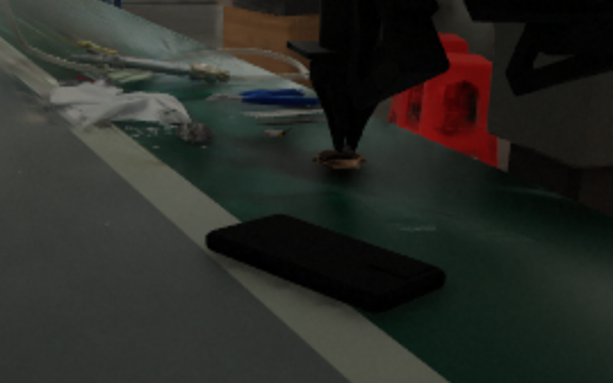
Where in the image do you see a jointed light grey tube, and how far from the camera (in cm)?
(117,60), 128.5 cm

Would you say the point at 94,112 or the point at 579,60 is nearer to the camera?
the point at 579,60

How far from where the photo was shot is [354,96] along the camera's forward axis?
1.375 feet

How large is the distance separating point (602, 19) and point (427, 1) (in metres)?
0.070

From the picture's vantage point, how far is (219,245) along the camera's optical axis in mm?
682

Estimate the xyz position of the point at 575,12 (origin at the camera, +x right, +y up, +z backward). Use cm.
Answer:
(10.1, 6.8, -34.9)

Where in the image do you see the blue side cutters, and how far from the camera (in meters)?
(251, 99), 1.172 meters

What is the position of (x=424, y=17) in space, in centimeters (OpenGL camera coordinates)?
(4.5, 6.6, -35.7)

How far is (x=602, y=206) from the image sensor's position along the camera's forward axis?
0.976 m

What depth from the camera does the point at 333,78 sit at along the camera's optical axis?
872 millimetres

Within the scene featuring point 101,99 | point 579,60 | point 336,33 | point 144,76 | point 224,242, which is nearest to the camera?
point 579,60

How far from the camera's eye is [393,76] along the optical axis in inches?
14.21

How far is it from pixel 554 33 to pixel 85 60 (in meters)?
1.043

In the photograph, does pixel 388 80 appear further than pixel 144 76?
No

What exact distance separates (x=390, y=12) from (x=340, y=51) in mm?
527

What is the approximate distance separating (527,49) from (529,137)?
21.46 inches

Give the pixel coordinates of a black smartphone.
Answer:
(372,279)

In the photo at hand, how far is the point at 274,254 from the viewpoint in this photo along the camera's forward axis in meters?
0.657

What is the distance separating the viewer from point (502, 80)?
101.6cm

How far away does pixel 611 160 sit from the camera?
934mm
